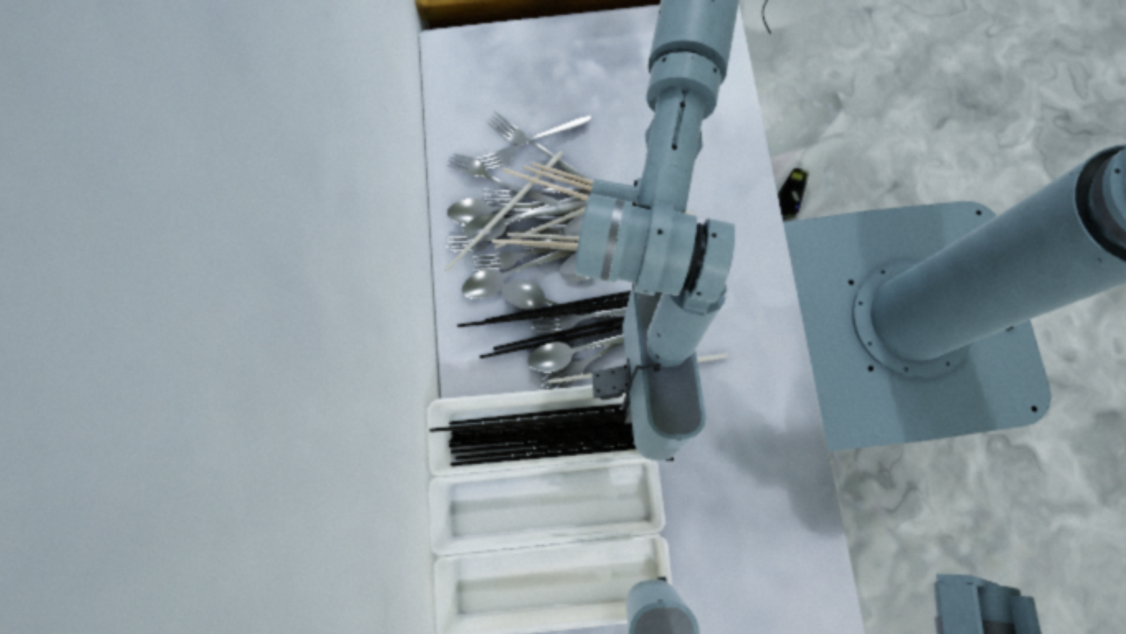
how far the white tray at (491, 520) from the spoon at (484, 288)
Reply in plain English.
From the white tray at (491, 520) to the spoon at (484, 288) it is 308 mm.
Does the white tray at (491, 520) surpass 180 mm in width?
No.
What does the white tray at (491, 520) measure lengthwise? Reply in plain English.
At its longest, the white tray at (491, 520) measures roughly 277 mm.
